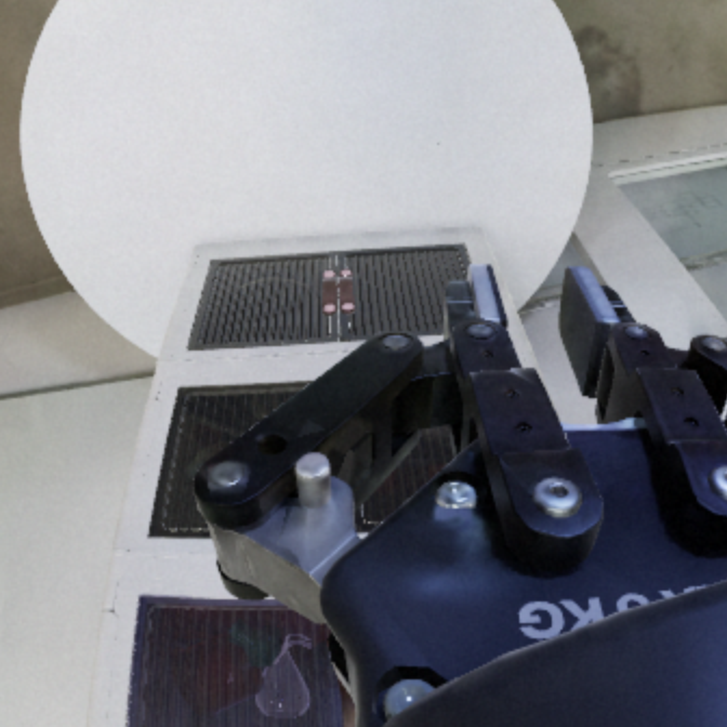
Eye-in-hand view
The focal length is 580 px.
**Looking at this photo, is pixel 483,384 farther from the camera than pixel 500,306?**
No.

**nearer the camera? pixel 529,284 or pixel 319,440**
Pixel 319,440.

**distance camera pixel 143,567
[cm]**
~49.8 centimeters.

